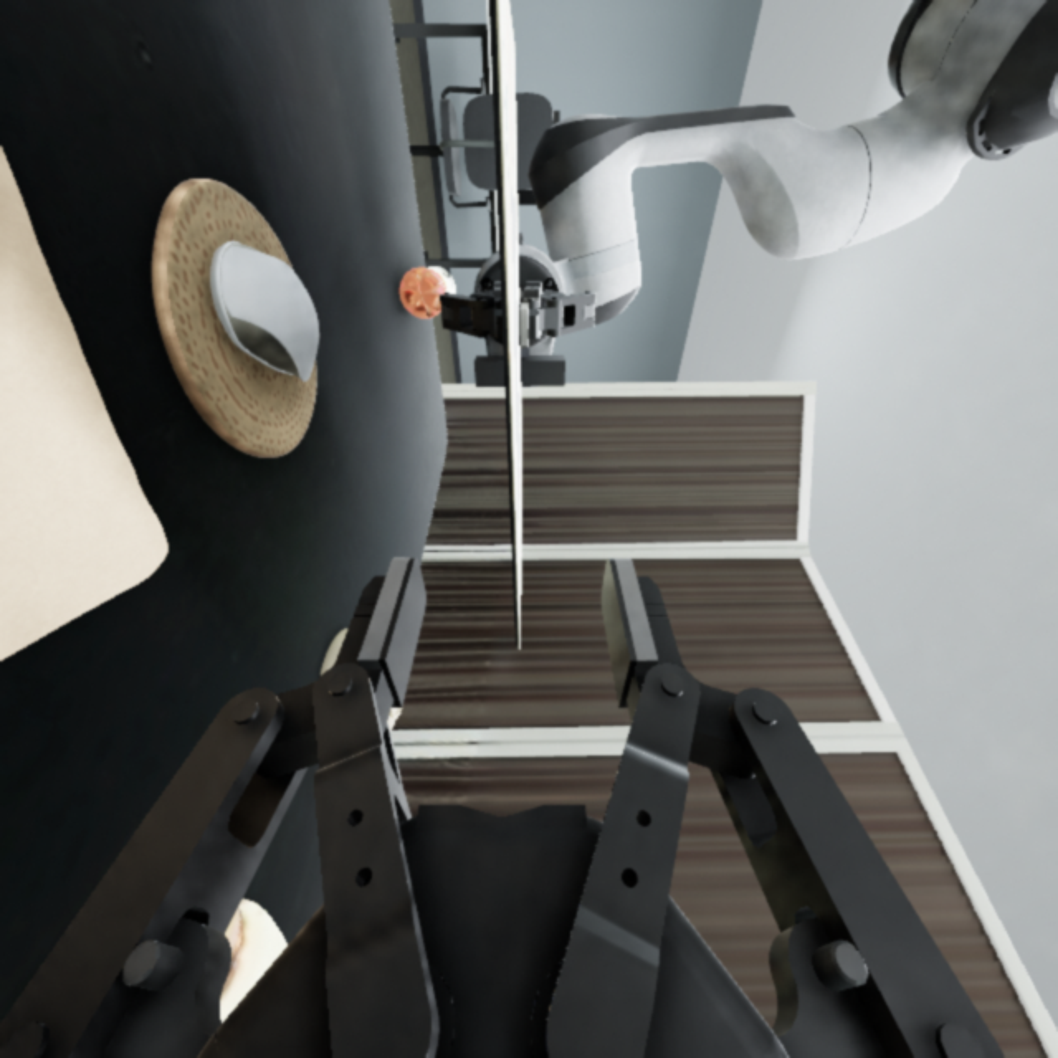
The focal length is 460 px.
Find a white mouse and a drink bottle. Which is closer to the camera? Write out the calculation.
White mouse: at (281, 331), depth ≈ 26.5 cm
Drink bottle: at (425, 306), depth ≈ 65.5 cm
Comparison: 26.5 < 65.5
Closer to the camera: white mouse
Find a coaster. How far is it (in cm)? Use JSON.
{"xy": [197, 210], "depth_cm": 23.5}
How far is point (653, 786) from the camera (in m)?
0.08
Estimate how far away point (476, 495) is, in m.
1.34
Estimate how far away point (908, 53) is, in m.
0.45
